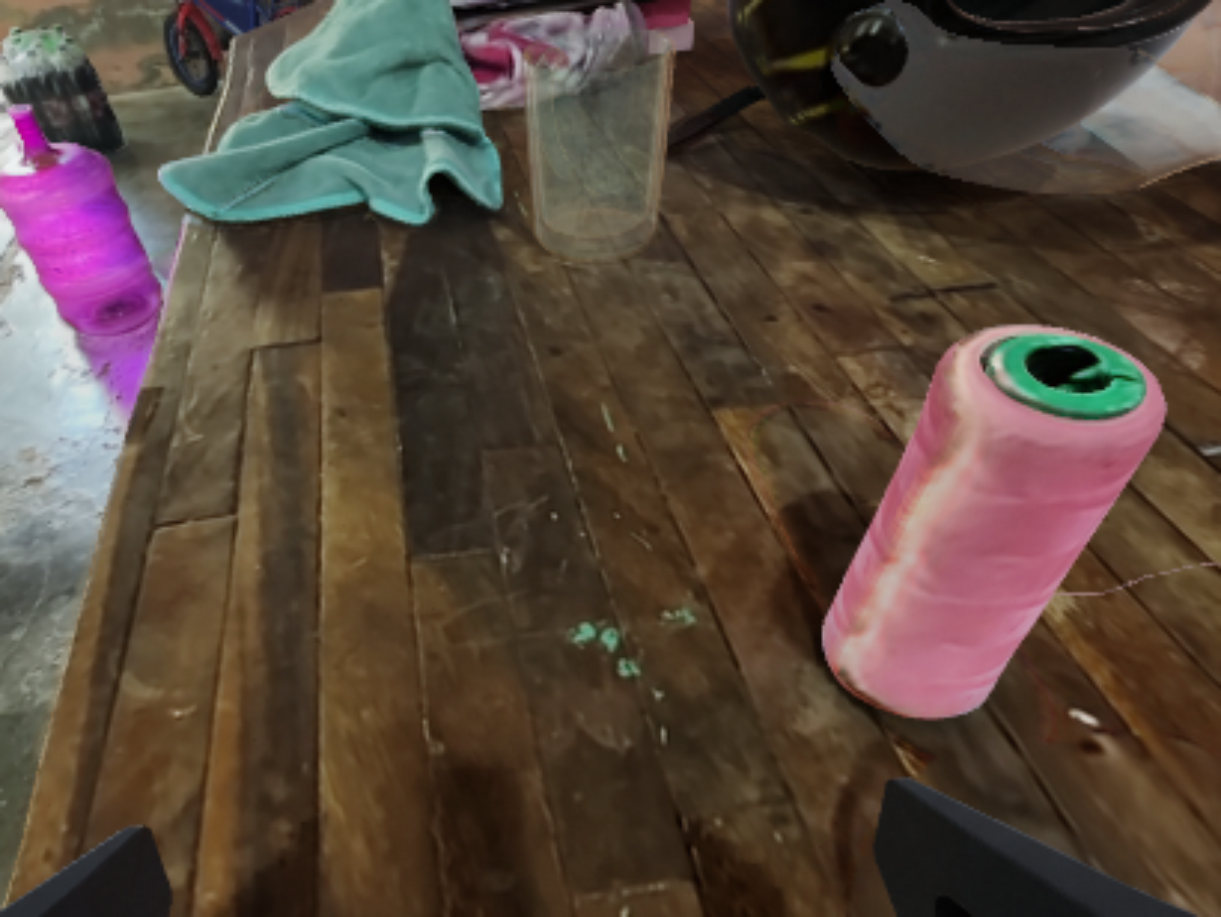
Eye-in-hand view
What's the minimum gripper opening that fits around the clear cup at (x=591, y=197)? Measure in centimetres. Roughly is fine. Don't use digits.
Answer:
Seven centimetres
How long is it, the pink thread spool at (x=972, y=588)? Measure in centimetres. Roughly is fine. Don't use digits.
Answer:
Eleven centimetres
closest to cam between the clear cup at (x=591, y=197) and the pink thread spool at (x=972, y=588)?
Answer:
The pink thread spool
